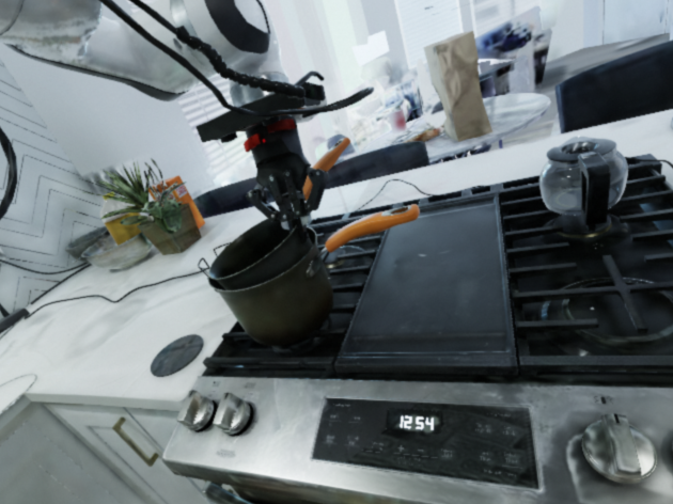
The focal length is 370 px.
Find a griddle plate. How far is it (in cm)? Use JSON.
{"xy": [433, 267], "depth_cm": 63.8}
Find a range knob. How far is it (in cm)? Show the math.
Location: (231, 410)
Opposite edges: (218, 408), (246, 422)
Size in pixels = sqrt((246 - 218)**2 + (422 - 408)**2) = 31 px
Actual size ~ 4.5 cm
Depth = focal length * actual size / size in pixels = 370 * 4.5 / 31 = 53.7 cm
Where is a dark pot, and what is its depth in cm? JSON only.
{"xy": [300, 292], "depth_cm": 54.8}
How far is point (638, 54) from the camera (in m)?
1.13
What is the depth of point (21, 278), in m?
1.39
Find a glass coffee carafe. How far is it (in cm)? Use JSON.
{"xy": [591, 174], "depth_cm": 52.1}
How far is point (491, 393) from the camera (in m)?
0.42
